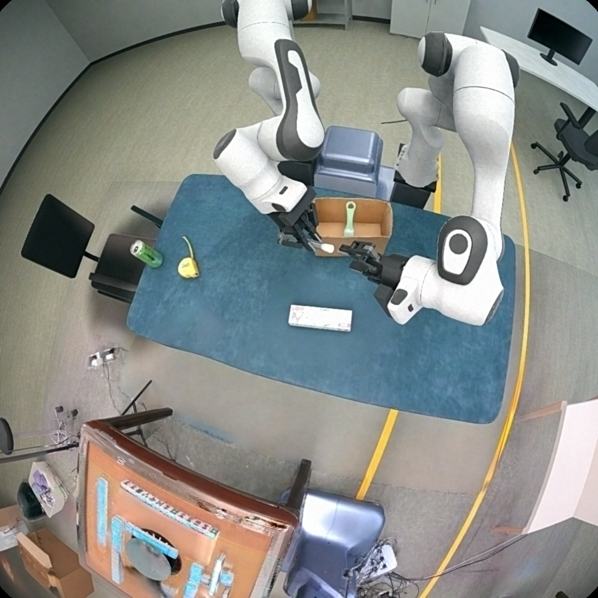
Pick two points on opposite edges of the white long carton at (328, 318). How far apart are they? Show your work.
Actual size ≈ 19.0 cm
Endpoints: (289, 315), (351, 321)
Apparent size = √((351 − 289)² + (321 − 315)²) = 62 px
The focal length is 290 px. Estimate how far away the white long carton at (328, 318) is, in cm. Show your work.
Depth = focal length × actual size / apparent size = 290 × 19.0 / 62 = 88.9 cm
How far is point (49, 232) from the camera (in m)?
1.061
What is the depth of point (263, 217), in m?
1.025
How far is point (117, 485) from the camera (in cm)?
84.0
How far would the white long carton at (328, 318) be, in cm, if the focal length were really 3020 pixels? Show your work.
Depth = focal length × actual size / apparent size = 3020 × 19.0 / 62 = 925.5 cm
